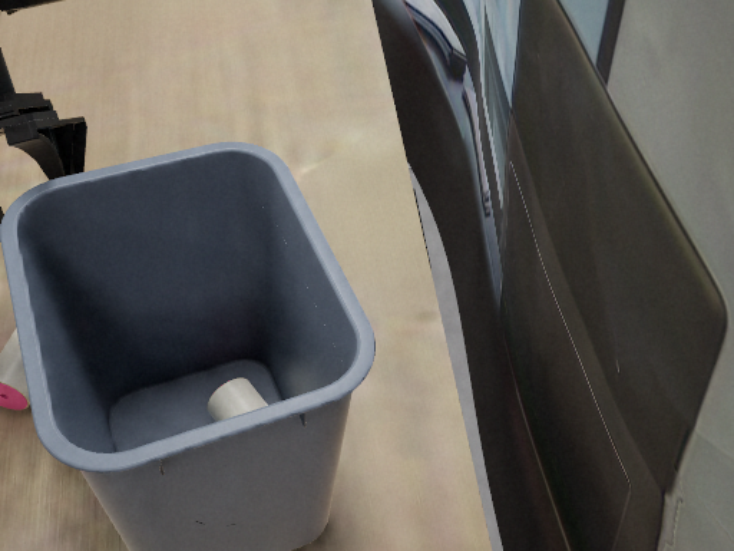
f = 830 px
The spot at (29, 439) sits 718 mm from the camera.
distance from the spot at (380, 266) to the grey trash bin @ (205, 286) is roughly 228 mm
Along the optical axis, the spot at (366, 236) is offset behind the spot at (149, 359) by 166 mm.
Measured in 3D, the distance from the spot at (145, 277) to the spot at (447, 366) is 294 mm.
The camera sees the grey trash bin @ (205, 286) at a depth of 698 mm.
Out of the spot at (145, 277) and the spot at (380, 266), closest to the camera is the spot at (145, 277).
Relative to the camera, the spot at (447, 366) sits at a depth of 789 mm.
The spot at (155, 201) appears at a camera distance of 619 mm.
